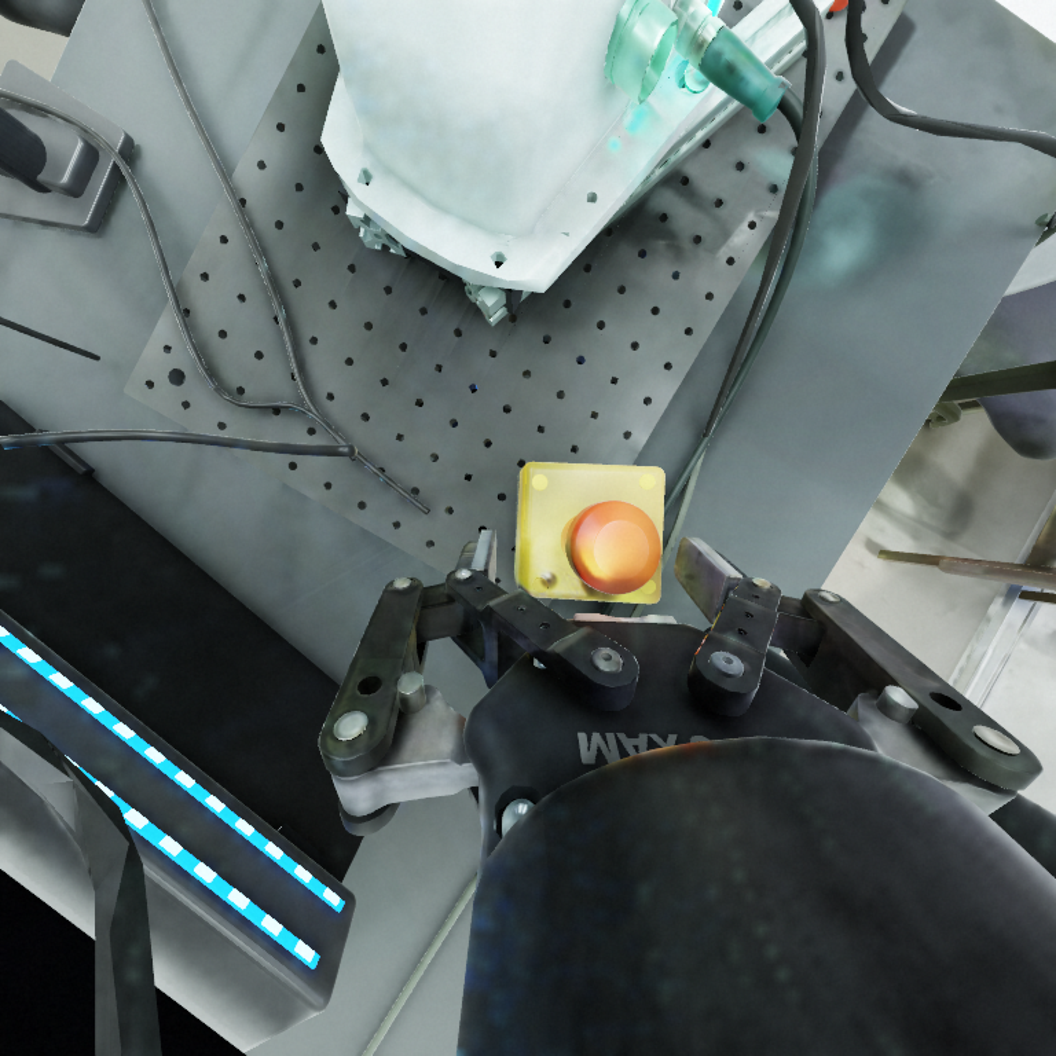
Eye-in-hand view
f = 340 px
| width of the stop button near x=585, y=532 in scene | 7 centimetres |
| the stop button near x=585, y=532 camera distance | 14 centimetres |
